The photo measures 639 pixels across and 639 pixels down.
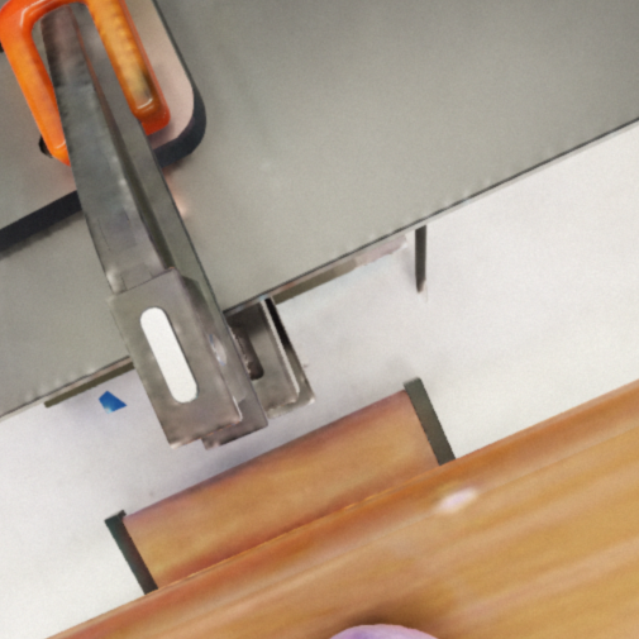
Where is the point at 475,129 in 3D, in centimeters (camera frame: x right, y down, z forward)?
(4.1, -4.6, 16.3)

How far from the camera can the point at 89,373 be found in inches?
6.57

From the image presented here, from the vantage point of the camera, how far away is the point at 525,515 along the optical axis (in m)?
0.149

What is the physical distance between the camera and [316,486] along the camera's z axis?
2.773ft

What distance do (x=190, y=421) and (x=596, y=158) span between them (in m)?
0.930

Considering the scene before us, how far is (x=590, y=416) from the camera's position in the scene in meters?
0.155

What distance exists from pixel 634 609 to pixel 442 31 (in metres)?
0.163

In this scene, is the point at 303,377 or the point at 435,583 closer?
the point at 435,583

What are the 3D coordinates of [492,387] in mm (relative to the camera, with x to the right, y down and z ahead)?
(273, 116, 900)

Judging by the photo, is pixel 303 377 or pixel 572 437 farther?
pixel 303 377

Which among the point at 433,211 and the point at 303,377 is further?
the point at 303,377

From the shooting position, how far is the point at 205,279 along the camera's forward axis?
142 millimetres

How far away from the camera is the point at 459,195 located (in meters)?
0.163

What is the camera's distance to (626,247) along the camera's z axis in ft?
2.945

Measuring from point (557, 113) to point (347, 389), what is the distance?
768mm

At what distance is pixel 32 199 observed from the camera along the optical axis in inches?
6.18

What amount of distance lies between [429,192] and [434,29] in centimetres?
3.9
